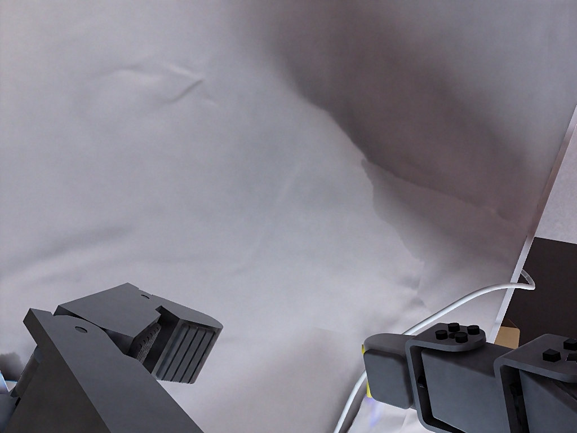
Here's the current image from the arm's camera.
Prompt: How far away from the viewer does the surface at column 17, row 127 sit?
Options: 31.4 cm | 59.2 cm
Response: 31.4 cm

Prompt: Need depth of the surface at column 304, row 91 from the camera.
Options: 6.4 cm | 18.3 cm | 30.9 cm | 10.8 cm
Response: 30.9 cm

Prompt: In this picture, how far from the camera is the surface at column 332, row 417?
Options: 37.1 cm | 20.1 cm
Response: 37.1 cm

